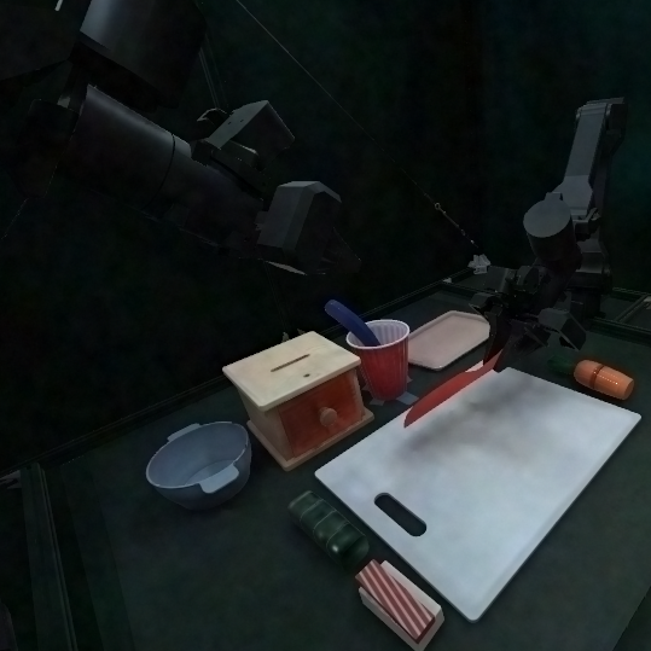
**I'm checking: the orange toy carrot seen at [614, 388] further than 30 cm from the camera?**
Yes

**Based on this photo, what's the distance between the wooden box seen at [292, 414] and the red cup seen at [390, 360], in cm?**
Approx. 16.6 cm

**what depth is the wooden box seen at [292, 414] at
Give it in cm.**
Approx. 55.8 cm

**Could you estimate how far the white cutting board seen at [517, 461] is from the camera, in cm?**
Approx. 45.7 cm

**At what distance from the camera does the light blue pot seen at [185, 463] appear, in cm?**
Approx. 61.7 cm

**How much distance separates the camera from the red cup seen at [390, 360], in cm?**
Approx. 62.1 cm

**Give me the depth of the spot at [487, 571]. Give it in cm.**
Approx. 35.0 cm

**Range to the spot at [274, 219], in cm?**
Approx. 30.9 cm

